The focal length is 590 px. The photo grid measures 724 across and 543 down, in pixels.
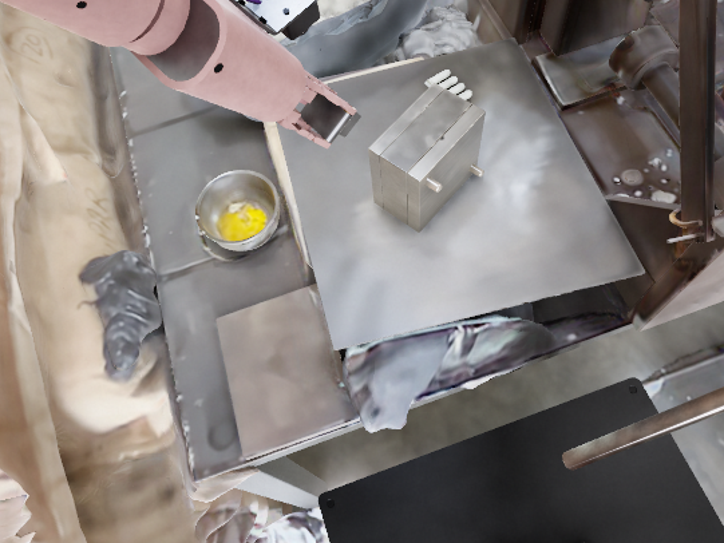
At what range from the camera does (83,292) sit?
2.170 feet

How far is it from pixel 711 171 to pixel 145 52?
1.253ft

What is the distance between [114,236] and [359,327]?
36.4cm

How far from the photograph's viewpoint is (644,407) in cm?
97.7

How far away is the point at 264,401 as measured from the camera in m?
0.62

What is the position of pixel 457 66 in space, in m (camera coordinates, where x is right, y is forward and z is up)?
(0.110, 0.680, 0.238)

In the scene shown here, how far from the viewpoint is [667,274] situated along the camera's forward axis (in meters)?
0.53

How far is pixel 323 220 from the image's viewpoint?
60.3 cm

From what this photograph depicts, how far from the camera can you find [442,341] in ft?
1.83

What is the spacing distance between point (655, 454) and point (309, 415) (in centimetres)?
63.3

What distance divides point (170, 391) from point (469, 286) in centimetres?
34.6

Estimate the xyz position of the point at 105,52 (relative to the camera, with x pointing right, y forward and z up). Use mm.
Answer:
(-393, 890, 334)

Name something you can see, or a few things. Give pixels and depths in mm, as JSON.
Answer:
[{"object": "dark grey rag", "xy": [127, 296], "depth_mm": 652}, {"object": "silver mould block", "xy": [423, 122], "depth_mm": 533}, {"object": "mould plate", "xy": [448, 170], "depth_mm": 547}, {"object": "brown flat board", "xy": [303, 399], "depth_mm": 615}]

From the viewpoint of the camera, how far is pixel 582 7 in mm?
611

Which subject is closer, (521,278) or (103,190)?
(521,278)

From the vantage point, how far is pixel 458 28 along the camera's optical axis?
73.4 cm

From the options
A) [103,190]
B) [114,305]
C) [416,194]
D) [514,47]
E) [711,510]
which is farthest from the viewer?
[711,510]

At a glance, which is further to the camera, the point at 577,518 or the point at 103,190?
the point at 577,518
